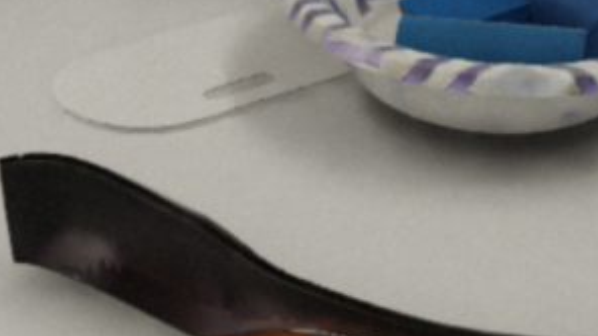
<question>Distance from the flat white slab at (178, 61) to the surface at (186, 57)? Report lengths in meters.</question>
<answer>0.004 m</answer>
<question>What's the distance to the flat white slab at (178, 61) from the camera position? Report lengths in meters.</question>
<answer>0.504 m</answer>
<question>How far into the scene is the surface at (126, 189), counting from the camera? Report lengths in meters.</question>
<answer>0.375 m</answer>
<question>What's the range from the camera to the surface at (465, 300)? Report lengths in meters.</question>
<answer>0.387 m</answer>
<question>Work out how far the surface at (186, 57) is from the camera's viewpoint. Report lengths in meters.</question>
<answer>0.507 m</answer>
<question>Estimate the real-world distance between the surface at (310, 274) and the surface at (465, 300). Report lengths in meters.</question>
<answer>0.045 m</answer>
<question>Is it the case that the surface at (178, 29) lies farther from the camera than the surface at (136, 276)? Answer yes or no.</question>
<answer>yes</answer>
